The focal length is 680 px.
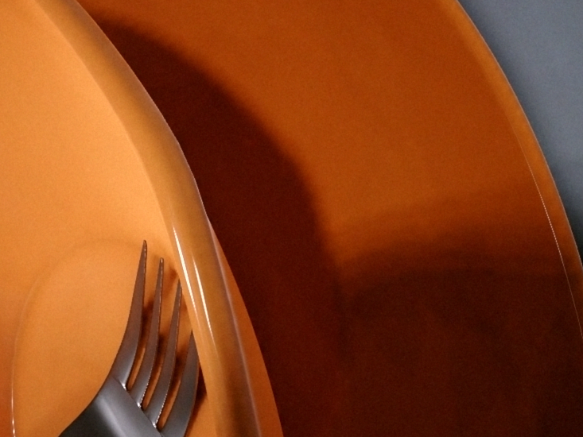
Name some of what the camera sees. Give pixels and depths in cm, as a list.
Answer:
- silver fork [137,431]: 14.6 cm

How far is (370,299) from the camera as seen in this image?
11.3 cm

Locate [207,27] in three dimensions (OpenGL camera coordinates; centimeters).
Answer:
(-1.6, 3.7, -13.3)

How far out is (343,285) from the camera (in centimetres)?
11.8

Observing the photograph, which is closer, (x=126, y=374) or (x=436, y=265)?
(x=436, y=265)

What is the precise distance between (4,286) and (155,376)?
2.31 inches

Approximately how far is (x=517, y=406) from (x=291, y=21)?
0.235 ft

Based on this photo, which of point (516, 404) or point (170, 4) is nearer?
point (516, 404)

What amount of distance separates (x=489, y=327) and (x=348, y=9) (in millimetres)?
53

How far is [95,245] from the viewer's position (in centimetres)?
15.8

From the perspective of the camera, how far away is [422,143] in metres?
0.101

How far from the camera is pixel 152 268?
0.144m

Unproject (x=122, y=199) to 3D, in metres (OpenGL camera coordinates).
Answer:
(-0.032, 0.004, -0.130)

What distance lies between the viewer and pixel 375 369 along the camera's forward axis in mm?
114

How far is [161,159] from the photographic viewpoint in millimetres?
51

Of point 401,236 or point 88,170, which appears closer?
point 401,236

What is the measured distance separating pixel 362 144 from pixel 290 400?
5.2 centimetres

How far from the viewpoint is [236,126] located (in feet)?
0.435
